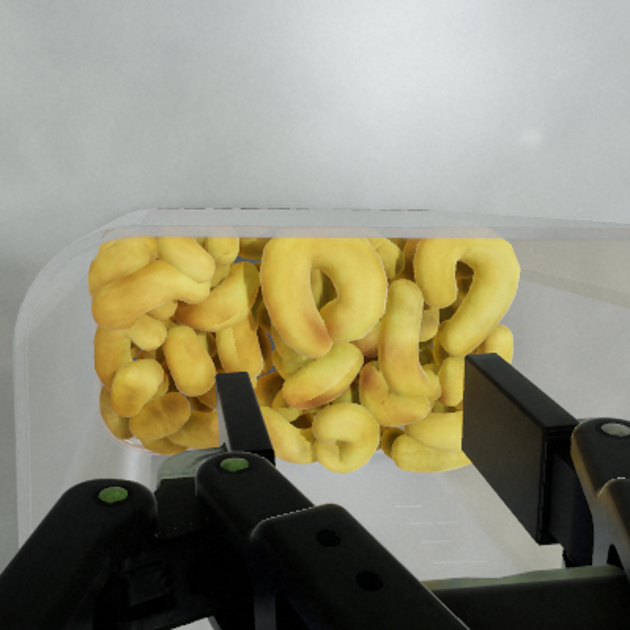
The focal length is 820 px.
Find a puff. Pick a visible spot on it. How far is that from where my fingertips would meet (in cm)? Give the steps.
Where the fingertips would meet: pixel (358, 403), depth ≈ 17.2 cm
Puff: pixel (344, 270), depth ≈ 25.4 cm
Forward = object depth - fingertip depth = 25.4 - 17.2 = 8.2 cm
Right of the fingertips ≈ 1.2 cm
Down from the fingertips ≈ -3.2 cm
Straight-line distance = √(forward² + right² + down²) = √(8.2² + 1.2² + (-3.2)²) = 8.9 cm
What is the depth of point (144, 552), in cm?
11.4
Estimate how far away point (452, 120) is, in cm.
30.9
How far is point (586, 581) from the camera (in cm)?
9.5
